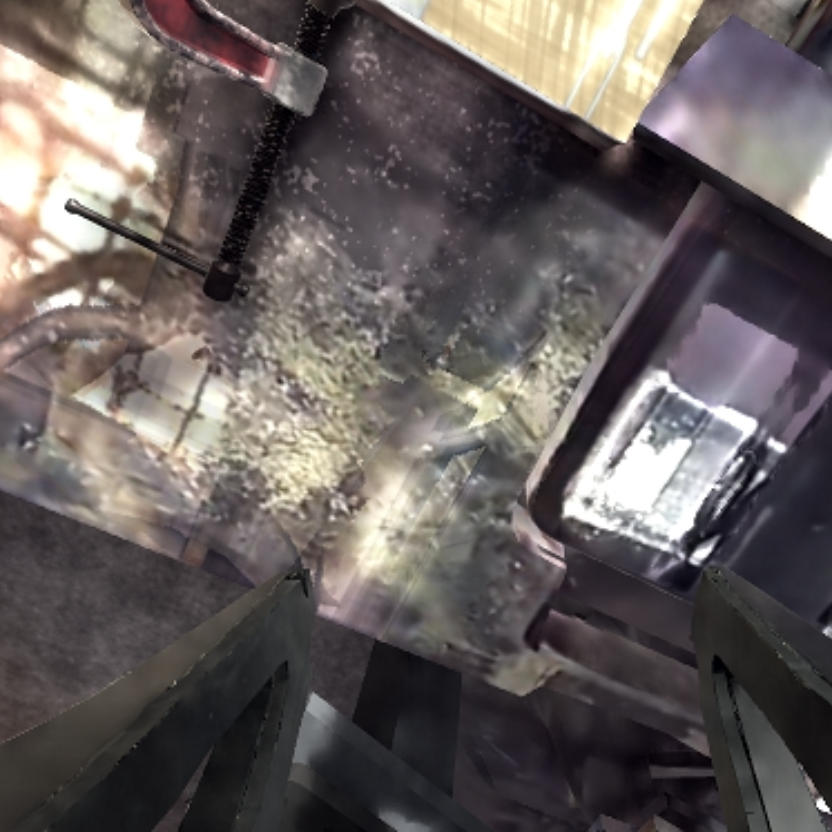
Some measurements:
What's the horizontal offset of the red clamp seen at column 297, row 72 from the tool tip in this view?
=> left by 2.8in
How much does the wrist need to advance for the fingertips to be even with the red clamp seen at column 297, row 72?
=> around 6.3in
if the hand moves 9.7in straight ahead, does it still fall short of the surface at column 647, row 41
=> no
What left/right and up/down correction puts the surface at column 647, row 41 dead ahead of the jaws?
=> right by 1.7in; up by 3.5in
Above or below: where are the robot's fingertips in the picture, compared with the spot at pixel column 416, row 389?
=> below
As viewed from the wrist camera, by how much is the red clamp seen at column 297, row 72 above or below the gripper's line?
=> up by 3.2in
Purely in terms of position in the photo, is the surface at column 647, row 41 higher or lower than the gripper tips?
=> higher
